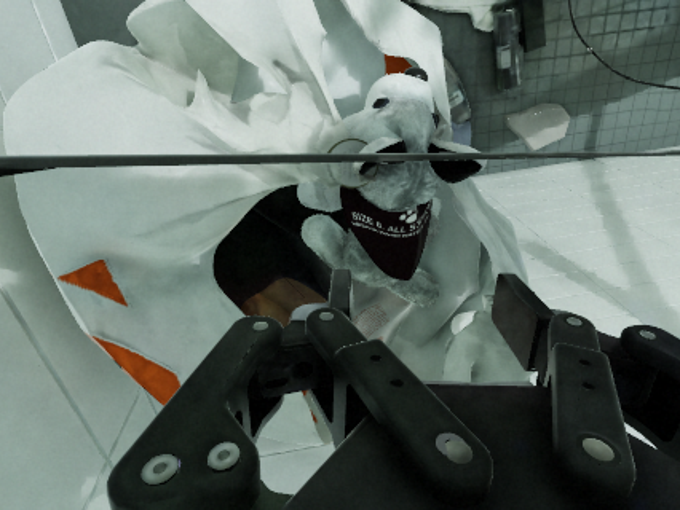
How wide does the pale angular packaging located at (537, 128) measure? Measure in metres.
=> 0.18 meters
